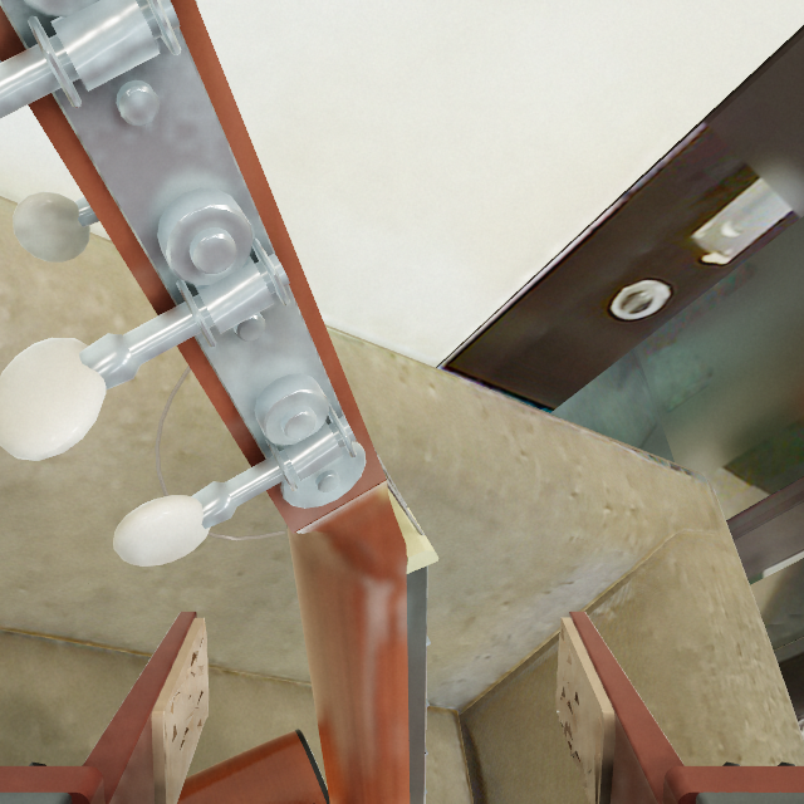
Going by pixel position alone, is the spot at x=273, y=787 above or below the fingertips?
The spot at x=273, y=787 appears below the fingertips in the photo.

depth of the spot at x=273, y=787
0.564 m or so.

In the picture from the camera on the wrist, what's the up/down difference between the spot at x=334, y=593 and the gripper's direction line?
0.008 m up in the tool frame.

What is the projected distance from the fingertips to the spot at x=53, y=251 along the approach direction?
Close to 0.008 m.

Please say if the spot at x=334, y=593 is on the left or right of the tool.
Looks like left.

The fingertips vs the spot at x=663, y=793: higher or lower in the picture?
In the picture, the fingertips appear higher than the spot at x=663, y=793.

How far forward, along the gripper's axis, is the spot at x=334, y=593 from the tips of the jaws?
Looks like 0.019 m.

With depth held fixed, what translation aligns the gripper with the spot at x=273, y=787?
The move is 0.067 m to the left and 0.253 m down.

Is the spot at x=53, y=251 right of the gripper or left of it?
Pretty sure it's left.

